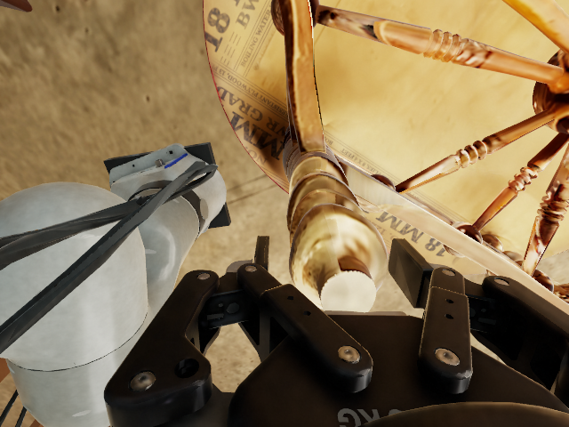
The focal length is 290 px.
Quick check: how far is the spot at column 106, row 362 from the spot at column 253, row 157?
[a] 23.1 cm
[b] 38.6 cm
[b] 38.6 cm
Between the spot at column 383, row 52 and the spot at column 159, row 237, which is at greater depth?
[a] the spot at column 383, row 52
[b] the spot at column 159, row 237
[a] the spot at column 383, row 52
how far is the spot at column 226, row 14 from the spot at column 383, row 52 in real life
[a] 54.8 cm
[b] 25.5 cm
[b] 25.5 cm
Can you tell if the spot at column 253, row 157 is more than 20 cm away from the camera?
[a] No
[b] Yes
[b] Yes
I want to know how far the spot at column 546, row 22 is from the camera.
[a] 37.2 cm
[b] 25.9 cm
[b] 25.9 cm
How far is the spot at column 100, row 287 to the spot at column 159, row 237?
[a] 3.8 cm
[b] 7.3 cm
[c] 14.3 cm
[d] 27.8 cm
[c] 14.3 cm
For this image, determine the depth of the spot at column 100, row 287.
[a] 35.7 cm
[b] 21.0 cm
[b] 21.0 cm
